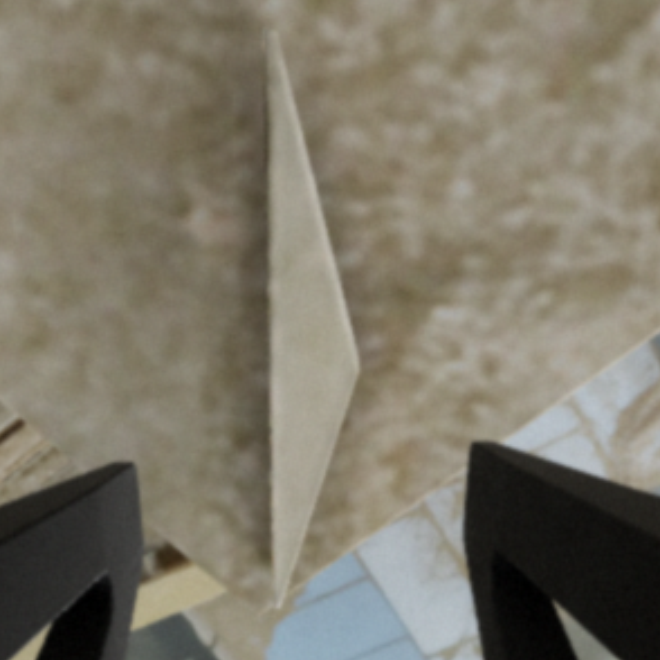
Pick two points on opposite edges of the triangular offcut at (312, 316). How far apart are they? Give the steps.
Actual span ≈ 1.2 cm
Edge pixels: (267, 317), (347, 316)
Span in pixels = √((347 - 267)² + (317 - 316)²) = 80 px
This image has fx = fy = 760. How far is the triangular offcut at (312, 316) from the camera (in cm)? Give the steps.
Depth = focal length · actual span / span in pixels = 760 · 1.2 / 80 = 11.4 cm
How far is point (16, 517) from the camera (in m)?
0.06
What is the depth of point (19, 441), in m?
0.38
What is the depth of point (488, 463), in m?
0.08
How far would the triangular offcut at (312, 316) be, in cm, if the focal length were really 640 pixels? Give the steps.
Depth = focal length · actual span / span in pixels = 640 · 1.2 / 80 = 9.6 cm
